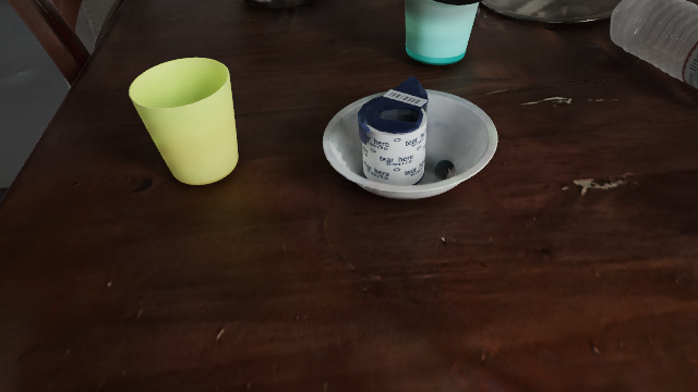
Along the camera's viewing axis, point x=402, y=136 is 395 millimetres out.
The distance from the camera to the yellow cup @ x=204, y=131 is 412 millimetres.
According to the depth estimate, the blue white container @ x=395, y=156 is 406 millimetres from the camera.
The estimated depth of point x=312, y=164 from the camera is 467 millimetres.
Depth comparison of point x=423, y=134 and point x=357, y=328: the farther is point x=423, y=134.
